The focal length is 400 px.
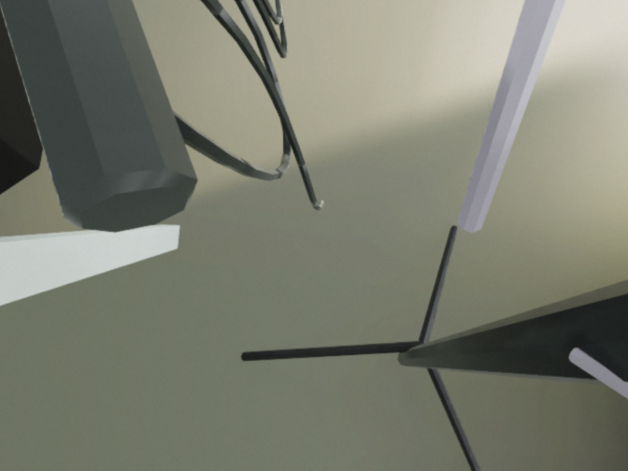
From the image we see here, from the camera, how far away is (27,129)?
32.89 inches

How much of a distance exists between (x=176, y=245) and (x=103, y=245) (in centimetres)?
35.4

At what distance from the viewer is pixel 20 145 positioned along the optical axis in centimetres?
81.3

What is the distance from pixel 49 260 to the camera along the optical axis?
1.342ft

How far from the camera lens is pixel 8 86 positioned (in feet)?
2.560

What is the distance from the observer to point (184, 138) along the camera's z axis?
0.217ft

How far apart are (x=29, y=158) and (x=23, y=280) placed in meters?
0.587

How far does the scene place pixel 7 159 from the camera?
804mm

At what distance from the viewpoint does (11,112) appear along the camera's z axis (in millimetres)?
789

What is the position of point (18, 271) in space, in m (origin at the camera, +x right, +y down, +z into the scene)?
(-0.242, 0.030, 0.364)

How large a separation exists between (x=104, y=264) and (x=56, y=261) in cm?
10.9

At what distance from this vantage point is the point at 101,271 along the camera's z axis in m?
0.523

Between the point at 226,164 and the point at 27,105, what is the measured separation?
0.946m

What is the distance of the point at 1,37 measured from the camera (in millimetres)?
759

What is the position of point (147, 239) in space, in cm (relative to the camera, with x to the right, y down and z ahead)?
(-26.8, 0.7, 69.0)

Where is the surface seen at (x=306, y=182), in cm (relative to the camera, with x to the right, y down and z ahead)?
(-0.3, -2.5, 19.0)
